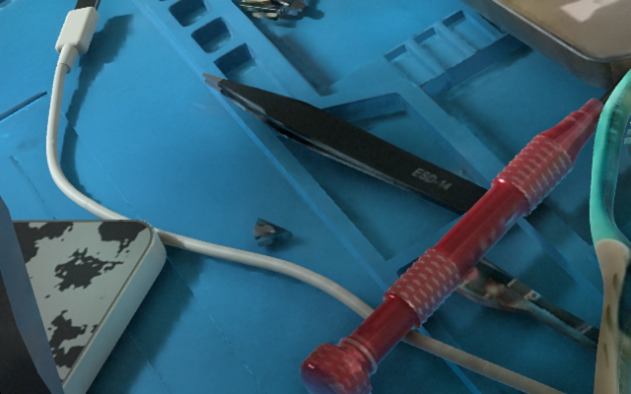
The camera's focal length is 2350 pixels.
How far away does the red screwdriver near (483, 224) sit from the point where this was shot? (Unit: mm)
512
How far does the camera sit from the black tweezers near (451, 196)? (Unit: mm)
543
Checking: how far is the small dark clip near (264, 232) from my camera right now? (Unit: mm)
560
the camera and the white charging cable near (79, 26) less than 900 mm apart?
yep
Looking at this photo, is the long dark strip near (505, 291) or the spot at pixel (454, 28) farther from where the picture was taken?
spot at pixel (454, 28)
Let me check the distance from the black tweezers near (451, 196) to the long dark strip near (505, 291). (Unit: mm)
39
